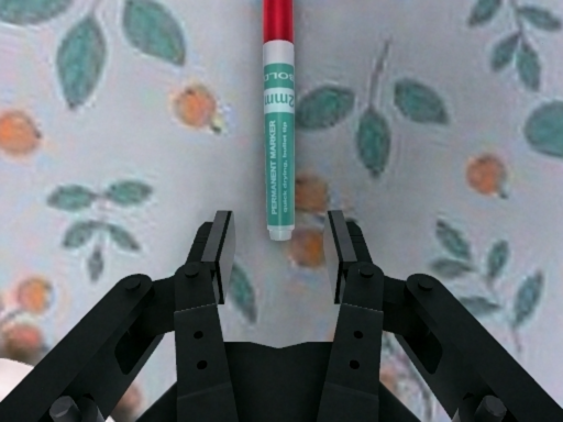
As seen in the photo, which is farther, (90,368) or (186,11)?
(186,11)

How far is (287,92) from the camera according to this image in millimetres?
178

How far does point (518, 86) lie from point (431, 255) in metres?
0.104

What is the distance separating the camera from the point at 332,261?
0.459 feet

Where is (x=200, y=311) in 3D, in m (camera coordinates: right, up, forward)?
(-0.023, -0.028, 0.098)

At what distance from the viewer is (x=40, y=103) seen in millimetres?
192

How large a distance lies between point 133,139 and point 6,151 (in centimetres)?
7.1

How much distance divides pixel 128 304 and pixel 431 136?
6.74 inches

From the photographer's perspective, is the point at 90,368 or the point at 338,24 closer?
the point at 90,368

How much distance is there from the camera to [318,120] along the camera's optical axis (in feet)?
0.634

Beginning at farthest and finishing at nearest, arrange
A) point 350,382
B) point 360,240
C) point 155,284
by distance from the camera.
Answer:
point 360,240 > point 155,284 > point 350,382

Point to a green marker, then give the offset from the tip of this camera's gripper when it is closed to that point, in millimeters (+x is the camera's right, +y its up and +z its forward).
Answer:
[282, 119], offset (1, 57, 19)

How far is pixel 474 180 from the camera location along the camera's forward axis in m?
0.196

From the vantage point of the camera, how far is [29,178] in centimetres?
19.5

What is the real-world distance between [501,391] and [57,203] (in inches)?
8.47

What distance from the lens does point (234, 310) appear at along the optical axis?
0.656 ft

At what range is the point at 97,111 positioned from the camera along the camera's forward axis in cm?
19.3

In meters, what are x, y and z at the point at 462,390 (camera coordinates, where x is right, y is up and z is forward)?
(0.049, -0.049, 0.095)
